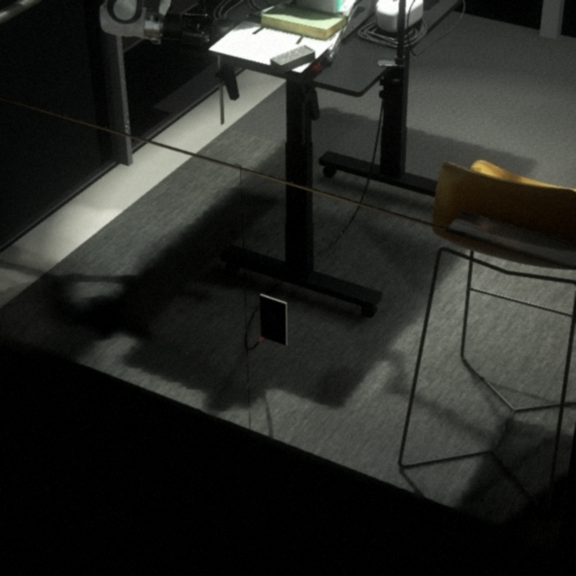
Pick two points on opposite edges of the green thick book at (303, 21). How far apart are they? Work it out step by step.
Physical span: about 23.0 cm
Endpoints: (263, 13), (340, 29)
Apparent span = sqrt((340 - 263)^2 + (29 - 13)^2) = 79 px
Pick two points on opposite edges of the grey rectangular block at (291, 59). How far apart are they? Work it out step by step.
Physical span: about 13.6 cm
Endpoints: (270, 68), (314, 50)
Apparent span = sqrt((314 - 270)^2 + (68 - 50)^2) = 48 px
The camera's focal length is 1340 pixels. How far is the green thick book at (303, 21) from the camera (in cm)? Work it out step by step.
Distance = focal length * physical span / apparent span = 1340 * 23.0 / 79 = 390.1 cm
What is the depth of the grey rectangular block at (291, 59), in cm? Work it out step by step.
Distance = focal length * physical span / apparent span = 1340 * 13.6 / 48 = 379.7 cm
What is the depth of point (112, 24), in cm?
388.4
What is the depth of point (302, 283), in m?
4.430
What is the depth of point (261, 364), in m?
4.209
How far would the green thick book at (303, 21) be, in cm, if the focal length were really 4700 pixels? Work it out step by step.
Distance = focal length * physical span / apparent span = 4700 * 23.0 / 79 = 1368.4 cm
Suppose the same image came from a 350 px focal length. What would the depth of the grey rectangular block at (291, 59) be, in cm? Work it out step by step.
Distance = focal length * physical span / apparent span = 350 * 13.6 / 48 = 99.2 cm
